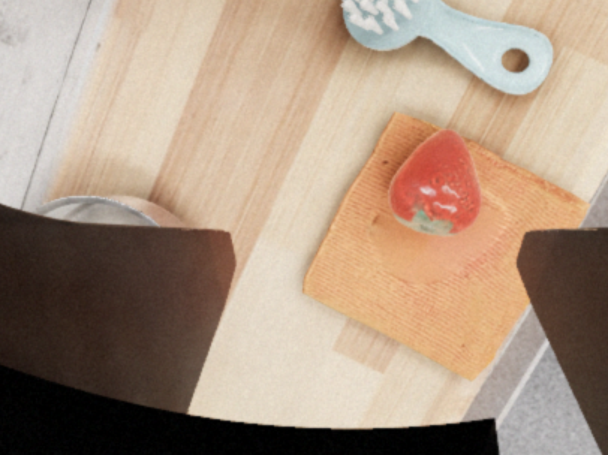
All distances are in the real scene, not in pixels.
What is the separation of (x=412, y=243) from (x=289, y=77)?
0.10 metres

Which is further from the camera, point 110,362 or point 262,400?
point 262,400

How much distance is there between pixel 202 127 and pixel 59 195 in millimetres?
87

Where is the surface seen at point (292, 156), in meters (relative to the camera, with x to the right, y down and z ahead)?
(-0.005, -0.036, 0.231)

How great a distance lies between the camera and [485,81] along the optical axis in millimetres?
201

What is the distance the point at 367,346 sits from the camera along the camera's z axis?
0.811ft

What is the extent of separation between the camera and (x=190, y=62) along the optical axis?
229 mm

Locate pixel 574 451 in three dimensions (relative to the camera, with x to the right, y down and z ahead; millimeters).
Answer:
(527, 434, 874)

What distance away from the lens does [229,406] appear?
0.883ft

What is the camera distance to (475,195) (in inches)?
7.10

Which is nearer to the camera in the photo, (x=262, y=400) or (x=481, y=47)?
(x=481, y=47)

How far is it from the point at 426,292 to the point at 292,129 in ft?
0.34

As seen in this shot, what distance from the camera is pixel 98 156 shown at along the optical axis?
248mm

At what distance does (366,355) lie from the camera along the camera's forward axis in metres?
0.25

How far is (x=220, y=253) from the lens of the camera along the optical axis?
0.11m

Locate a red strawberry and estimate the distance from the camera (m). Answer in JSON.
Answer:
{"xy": [430, 205], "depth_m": 0.178}

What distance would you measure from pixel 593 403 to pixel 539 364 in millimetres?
887

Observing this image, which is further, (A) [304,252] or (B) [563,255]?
(A) [304,252]
